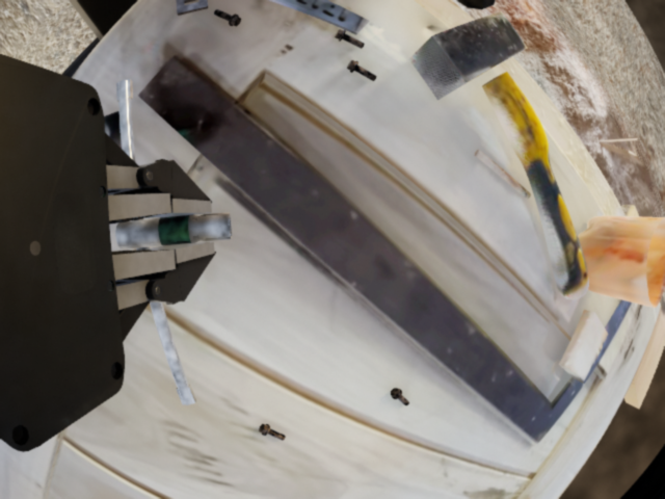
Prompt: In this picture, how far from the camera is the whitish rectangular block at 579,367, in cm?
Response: I'd say 29.6 cm.

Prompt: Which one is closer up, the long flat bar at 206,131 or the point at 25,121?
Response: Going with the point at 25,121.

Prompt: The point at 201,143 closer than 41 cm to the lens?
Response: Yes.

